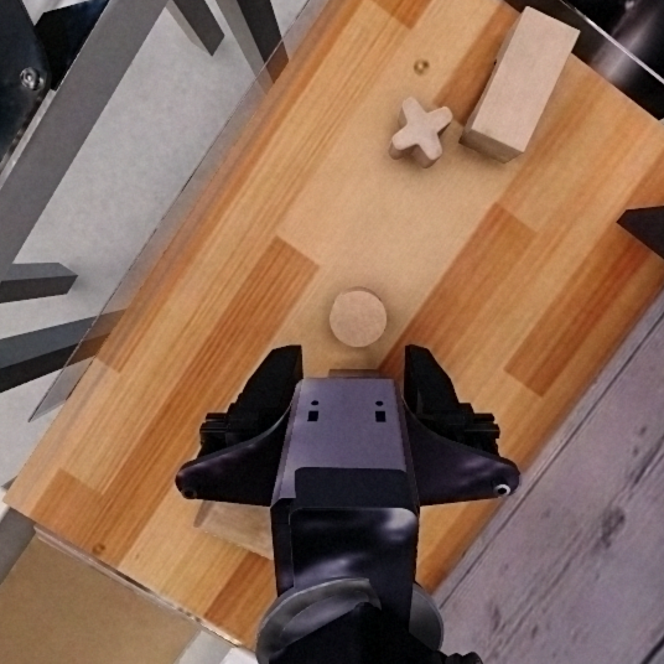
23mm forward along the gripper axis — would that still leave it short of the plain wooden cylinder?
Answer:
Yes.
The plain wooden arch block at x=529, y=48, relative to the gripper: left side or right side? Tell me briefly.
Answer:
Right!
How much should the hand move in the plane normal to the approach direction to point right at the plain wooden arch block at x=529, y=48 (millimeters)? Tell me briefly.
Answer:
It's 84mm right and 129mm up.
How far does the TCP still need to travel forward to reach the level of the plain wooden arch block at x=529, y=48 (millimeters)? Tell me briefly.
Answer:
Close to 74mm.
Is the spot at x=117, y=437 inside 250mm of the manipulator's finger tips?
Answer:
Yes.
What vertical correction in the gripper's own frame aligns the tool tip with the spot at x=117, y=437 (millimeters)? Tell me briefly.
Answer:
The gripper should go 71mm down.
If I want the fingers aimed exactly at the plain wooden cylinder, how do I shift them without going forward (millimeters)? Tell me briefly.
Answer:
Move the gripper 4mm right and 9mm up.
